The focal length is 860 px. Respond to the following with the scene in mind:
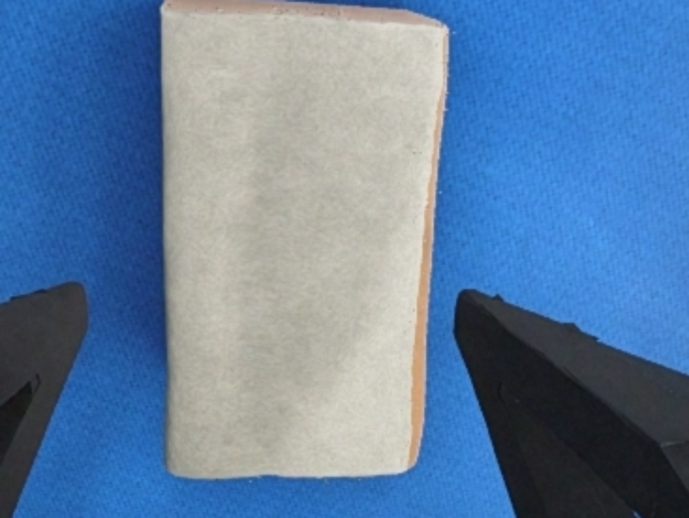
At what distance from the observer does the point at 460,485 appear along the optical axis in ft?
0.82

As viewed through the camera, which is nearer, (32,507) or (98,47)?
(98,47)

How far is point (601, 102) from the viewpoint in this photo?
214 millimetres

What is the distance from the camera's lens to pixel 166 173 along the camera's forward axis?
0.17 metres

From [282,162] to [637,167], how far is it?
9.7cm

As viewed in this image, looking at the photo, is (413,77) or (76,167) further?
(76,167)

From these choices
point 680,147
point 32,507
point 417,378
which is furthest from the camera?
point 32,507

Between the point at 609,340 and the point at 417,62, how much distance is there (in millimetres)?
105

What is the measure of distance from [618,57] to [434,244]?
0.06 m

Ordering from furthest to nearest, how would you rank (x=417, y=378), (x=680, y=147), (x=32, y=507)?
(x=32, y=507), (x=680, y=147), (x=417, y=378)

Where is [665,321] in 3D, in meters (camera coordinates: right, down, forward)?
(0.087, 0.017, 0.236)

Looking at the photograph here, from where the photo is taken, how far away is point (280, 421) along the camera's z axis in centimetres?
19.5

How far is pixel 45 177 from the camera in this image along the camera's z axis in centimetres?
21.2

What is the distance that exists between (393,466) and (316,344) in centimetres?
3.7

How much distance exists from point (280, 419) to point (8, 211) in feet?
0.29

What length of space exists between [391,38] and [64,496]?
0.528 feet

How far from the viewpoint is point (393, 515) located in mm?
253

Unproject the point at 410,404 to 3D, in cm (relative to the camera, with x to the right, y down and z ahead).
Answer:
(1.5, 3.4, 20.0)

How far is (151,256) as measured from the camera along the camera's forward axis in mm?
221

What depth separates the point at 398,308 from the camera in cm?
19.2

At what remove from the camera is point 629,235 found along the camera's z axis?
0.23 meters

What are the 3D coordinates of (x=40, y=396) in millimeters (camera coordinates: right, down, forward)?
(-53, 24, 147)
